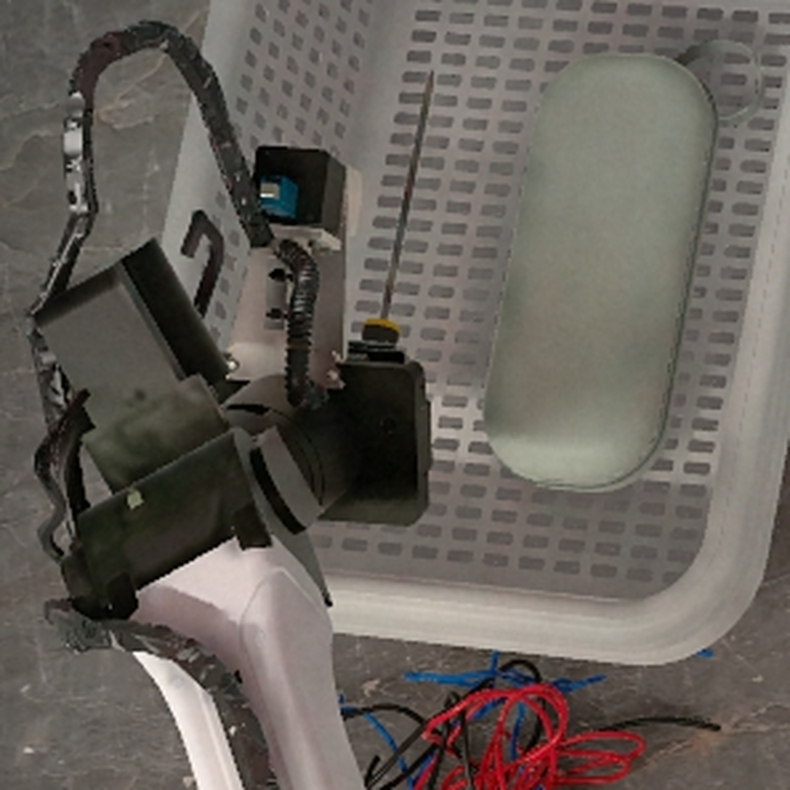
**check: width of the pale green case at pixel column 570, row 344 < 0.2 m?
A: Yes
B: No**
A: Yes

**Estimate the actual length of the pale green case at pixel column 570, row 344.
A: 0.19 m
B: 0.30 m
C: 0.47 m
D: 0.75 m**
A: 0.19 m

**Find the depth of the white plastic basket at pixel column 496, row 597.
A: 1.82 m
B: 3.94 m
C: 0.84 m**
A: 1.82 m

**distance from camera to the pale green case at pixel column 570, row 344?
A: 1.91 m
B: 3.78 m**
A: 1.91 m

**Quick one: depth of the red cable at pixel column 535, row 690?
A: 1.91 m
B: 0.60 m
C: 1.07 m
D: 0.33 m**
A: 1.91 m

